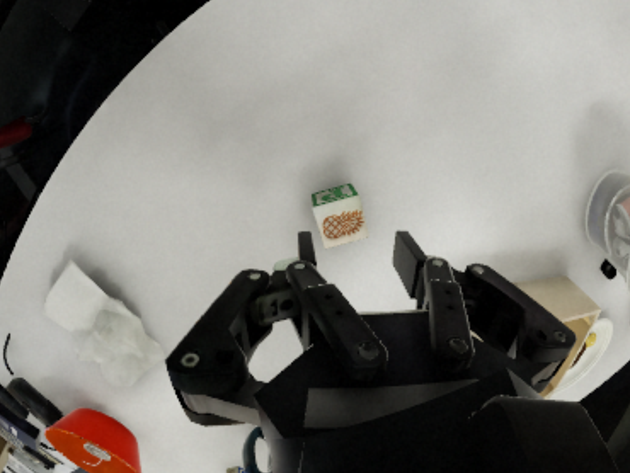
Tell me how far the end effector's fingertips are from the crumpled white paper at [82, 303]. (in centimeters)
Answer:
Roughly 25 centimeters
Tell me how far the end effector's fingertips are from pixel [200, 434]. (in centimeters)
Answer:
Roughly 36 centimeters
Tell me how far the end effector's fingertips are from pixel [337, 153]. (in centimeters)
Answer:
Roughly 7 centimeters
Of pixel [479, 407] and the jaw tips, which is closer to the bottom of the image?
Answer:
Pixel [479, 407]
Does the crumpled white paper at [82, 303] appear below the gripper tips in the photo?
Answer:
Yes
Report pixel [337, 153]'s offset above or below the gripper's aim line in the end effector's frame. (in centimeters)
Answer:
4 centimeters up
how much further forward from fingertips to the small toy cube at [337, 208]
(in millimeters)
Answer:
Roughly 19 millimeters
